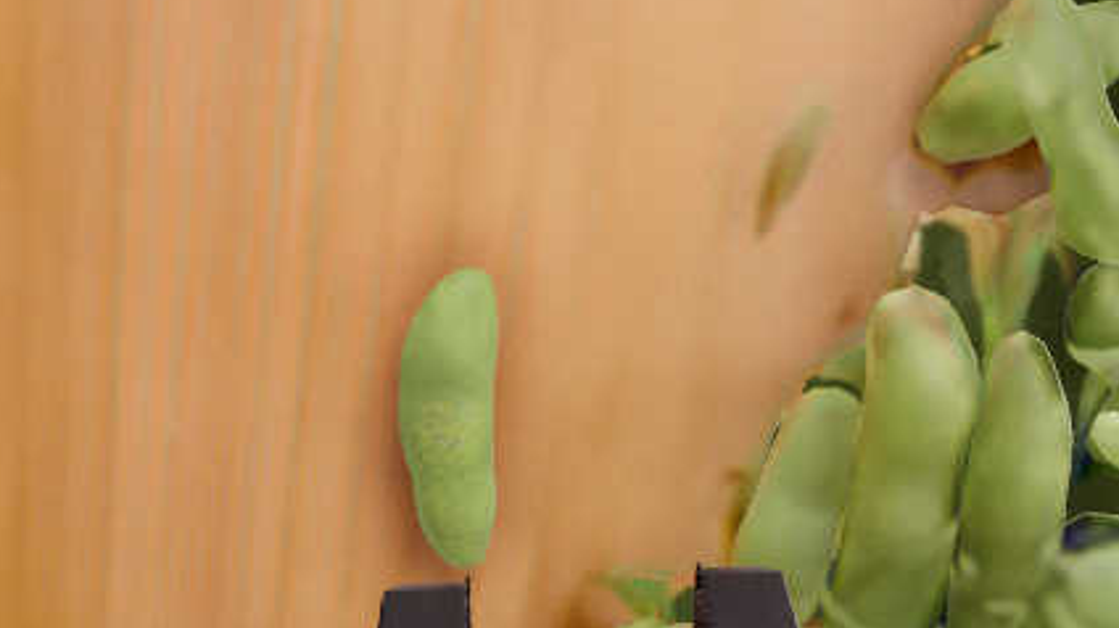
**Question:** Guess how far the green edamame pod seen at column 426, row 383 is from the lens.
**Answer:** 204 millimeters.

**Question:** will need to grip the green edamame pod seen at column 426, row 383, how wide is it
**Answer:** 11 millimeters.

